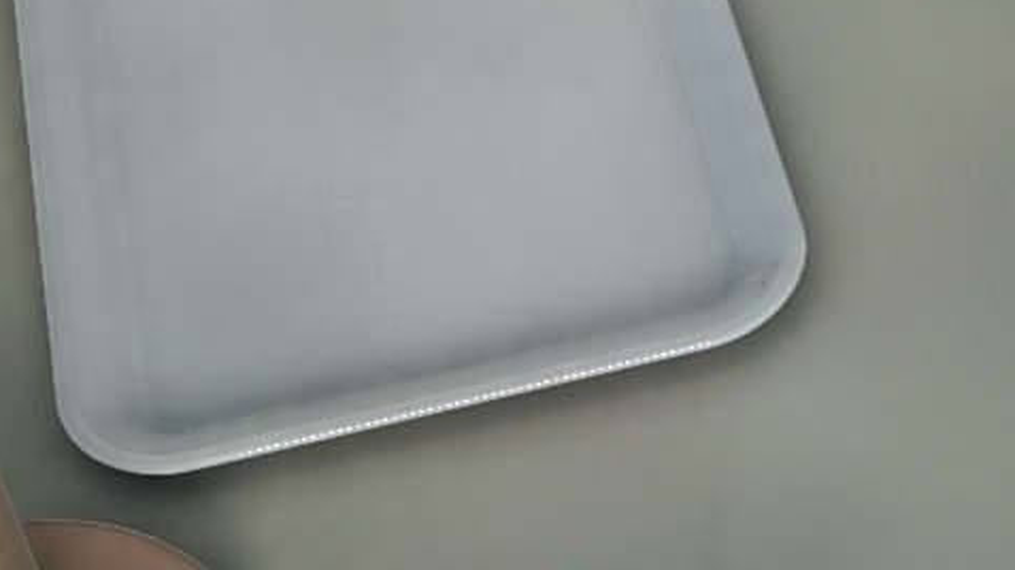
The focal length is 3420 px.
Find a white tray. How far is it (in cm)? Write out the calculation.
Location: (326, 98)
Opposite edges: (32, 169), (727, 4)
Size in pixels = sqrt((727 - 32)**2 + (169 - 4)**2) = 714 px
Physical size ~ 19.5 cm
Distance = focal length * physical size / size in pixels = 3420 * 19.5 / 714 = 93.4 cm
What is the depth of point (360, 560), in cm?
83.4
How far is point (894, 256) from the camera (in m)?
0.87
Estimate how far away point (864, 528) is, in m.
0.81
